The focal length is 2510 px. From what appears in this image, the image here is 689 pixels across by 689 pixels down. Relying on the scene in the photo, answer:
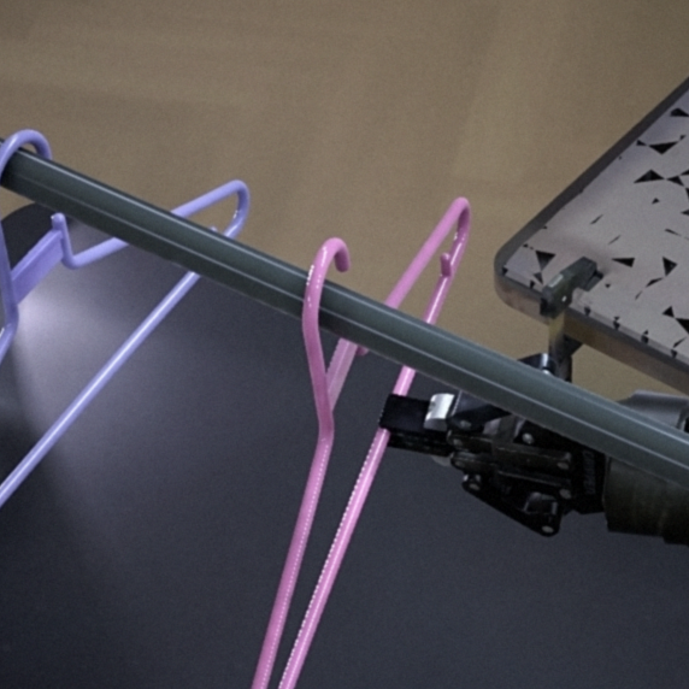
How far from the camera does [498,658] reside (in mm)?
1956

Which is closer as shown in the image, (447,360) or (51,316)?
(447,360)

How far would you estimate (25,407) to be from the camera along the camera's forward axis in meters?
2.18

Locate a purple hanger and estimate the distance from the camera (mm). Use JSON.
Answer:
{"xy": [62, 251], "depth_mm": 1321}

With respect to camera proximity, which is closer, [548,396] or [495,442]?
[548,396]

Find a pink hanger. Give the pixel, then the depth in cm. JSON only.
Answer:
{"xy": [340, 365], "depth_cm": 119.9}

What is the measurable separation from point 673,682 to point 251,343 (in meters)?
0.52

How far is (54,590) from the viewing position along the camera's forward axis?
6.656 feet

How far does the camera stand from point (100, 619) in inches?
78.91

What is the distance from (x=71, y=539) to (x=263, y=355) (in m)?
0.26

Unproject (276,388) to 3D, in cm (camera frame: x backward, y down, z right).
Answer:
(-218.3, 3.8, -5.9)

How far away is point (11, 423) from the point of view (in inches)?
85.37

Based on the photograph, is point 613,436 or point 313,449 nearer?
point 613,436

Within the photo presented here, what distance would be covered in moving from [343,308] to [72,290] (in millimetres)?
1162

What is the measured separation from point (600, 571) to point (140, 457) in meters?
0.41

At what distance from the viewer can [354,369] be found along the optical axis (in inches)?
86.41

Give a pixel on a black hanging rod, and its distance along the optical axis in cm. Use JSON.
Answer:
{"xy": [610, 428], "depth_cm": 108.5}

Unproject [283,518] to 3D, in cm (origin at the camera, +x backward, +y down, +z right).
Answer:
(-207.3, 14.4, -5.0)

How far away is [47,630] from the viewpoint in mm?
1999

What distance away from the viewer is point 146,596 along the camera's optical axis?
201.9cm
